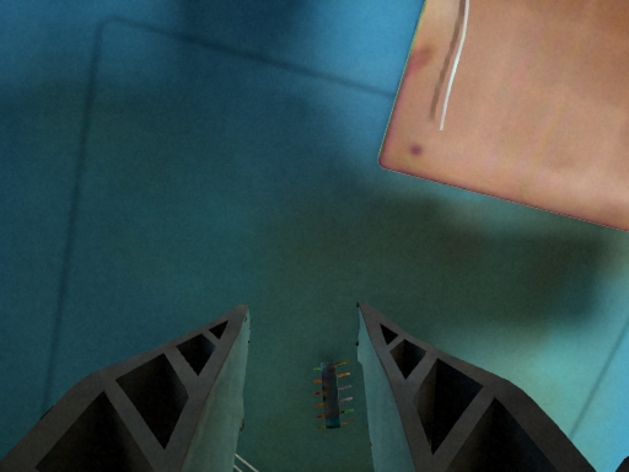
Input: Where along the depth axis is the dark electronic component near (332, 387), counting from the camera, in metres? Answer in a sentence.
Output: Seen from the camera, the dark electronic component near (332, 387) lies at a depth of 0.152 metres.
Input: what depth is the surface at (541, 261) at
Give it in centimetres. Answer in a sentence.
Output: The estimated depth of the surface at (541, 261) from the camera is 14.5 centimetres.
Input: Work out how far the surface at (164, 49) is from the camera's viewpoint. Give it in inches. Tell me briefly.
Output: The surface at (164, 49) is at a depth of 5.1 inches.
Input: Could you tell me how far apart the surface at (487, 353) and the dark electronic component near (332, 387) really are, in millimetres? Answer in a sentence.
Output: The straight-line distance between the surface at (487, 353) and the dark electronic component near (332, 387) is 35 millimetres.
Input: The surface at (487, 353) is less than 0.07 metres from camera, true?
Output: no
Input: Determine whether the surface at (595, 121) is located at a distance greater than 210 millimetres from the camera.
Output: no
